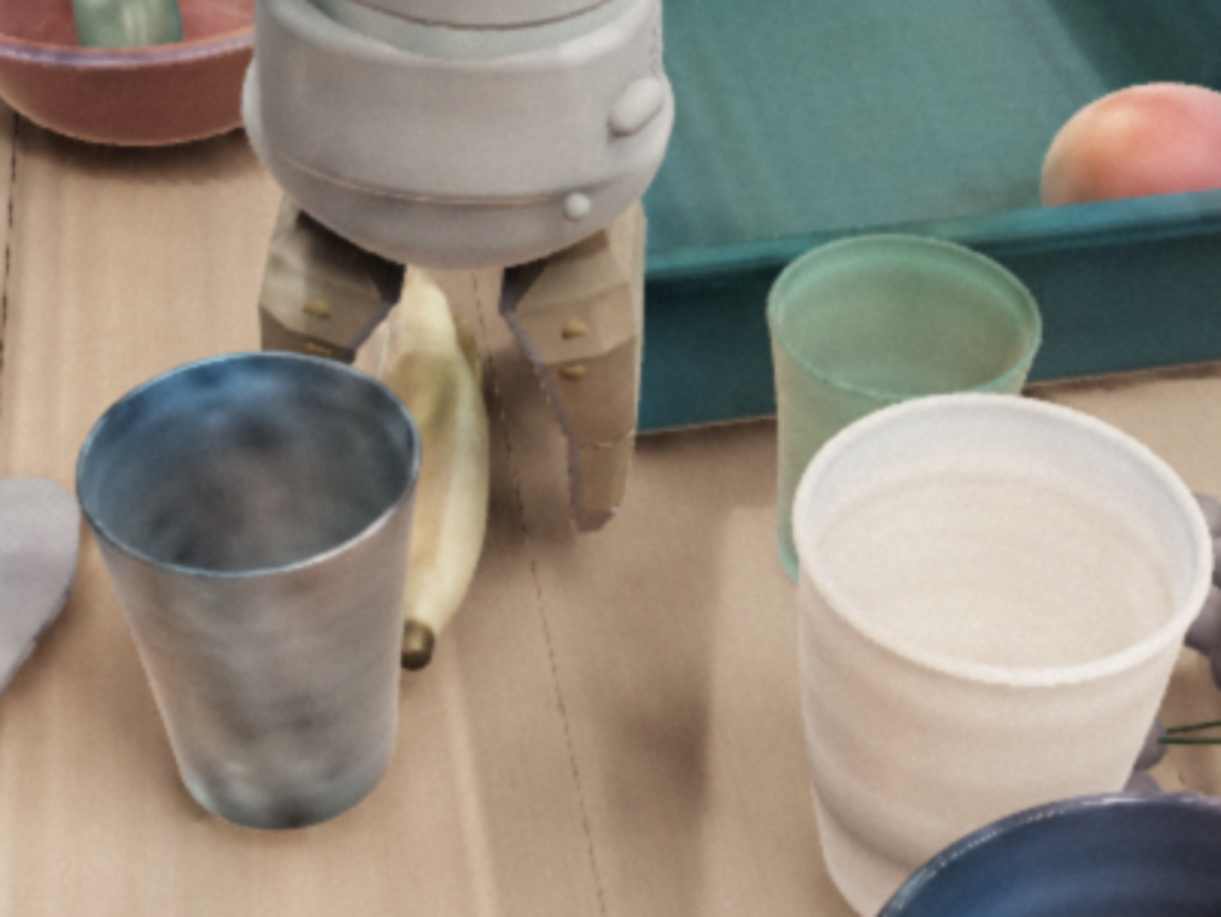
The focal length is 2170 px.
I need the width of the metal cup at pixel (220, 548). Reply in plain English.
Edge to edge, the metal cup at pixel (220, 548) spans 0.064 metres.
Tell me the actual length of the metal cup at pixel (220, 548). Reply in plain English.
The real-world length of the metal cup at pixel (220, 548) comes to approximately 0.114 metres.
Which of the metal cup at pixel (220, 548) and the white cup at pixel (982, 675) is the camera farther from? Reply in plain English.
From the camera's viewpoint, the farther of the metal cup at pixel (220, 548) and the white cup at pixel (982, 675) is the metal cup.
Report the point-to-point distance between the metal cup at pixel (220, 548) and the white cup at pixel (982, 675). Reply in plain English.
The estimated distance from the white cup at pixel (982, 675) to the metal cup at pixel (220, 548) is 0.204 metres.
